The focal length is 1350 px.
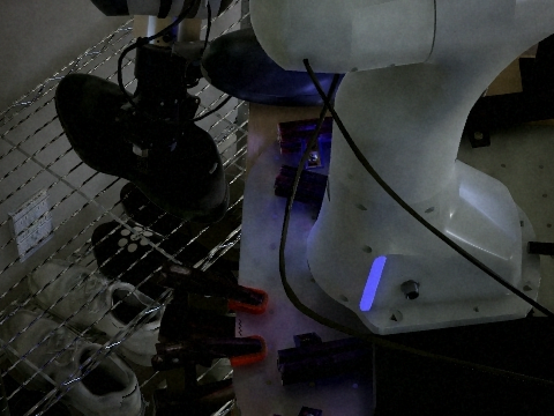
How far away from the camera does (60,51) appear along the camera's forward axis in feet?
6.769

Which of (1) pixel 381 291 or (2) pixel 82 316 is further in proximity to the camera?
(2) pixel 82 316

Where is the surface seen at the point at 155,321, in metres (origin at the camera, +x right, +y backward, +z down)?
(-0.192, -2.132, 0.180)

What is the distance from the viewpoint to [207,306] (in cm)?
218.0

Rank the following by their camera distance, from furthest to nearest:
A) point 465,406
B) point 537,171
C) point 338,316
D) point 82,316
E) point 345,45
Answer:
point 82,316, point 537,171, point 338,316, point 465,406, point 345,45

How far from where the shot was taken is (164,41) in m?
1.705

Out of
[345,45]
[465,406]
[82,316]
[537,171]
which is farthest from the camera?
[82,316]

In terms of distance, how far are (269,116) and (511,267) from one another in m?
0.372

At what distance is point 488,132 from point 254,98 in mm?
258

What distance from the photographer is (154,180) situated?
1824mm

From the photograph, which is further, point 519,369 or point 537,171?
point 537,171

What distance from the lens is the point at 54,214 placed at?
7.503 ft

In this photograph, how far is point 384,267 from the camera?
1.213 metres

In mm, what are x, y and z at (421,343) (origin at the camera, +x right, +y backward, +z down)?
(133, -1244, 125)

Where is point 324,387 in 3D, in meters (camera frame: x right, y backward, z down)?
(0.045, -1.263, 0.168)

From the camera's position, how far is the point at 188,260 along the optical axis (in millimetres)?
2278

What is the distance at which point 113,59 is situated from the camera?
219.3cm

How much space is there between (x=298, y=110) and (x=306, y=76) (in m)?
0.047

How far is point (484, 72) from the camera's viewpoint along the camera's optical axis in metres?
1.058

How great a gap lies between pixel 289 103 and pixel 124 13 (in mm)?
256

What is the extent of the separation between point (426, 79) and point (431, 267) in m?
0.206

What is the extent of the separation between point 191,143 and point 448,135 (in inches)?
31.35

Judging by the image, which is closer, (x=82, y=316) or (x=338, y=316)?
(x=338, y=316)
